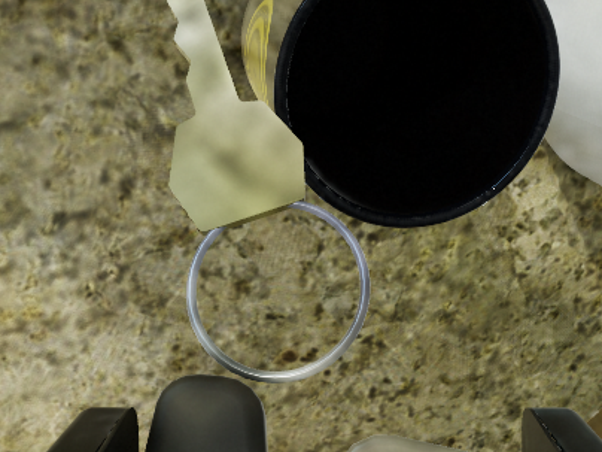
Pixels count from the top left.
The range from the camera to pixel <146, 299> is 0.291m.
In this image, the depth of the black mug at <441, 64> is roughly 0.249m.
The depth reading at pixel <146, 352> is 0.302m.
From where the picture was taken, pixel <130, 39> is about 0.244m away.
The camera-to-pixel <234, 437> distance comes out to 0.090m.
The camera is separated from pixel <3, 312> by 0.282m.
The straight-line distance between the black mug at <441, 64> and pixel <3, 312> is 0.211m.
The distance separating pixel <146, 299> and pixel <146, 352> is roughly 0.028m.
